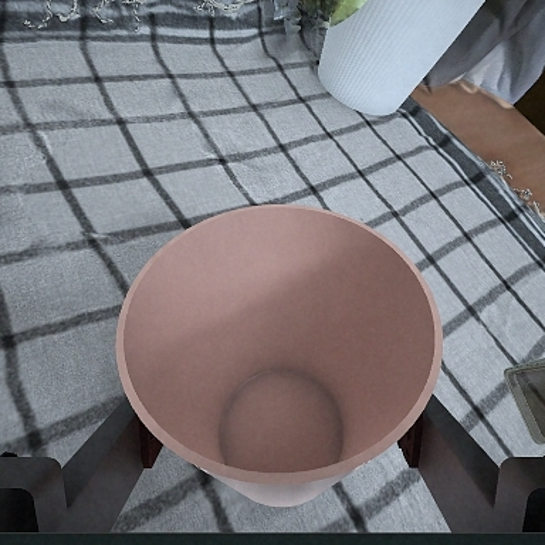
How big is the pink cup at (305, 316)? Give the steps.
True size ≈ 7.3 cm
Opposite edges: (172, 451), (385, 237)
Size in the image = √((385 − 172)² + (451 − 237)²) = 302 px
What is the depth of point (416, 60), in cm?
31.4
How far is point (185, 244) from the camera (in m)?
0.093
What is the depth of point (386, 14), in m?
0.283
